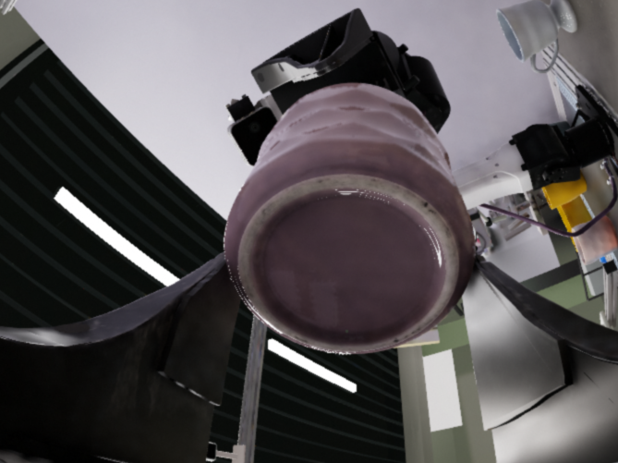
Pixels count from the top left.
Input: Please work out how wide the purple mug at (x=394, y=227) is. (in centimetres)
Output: 8 cm
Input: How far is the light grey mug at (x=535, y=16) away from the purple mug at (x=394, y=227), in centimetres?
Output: 48 cm
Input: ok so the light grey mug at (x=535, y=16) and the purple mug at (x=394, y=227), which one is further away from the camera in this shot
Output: The light grey mug
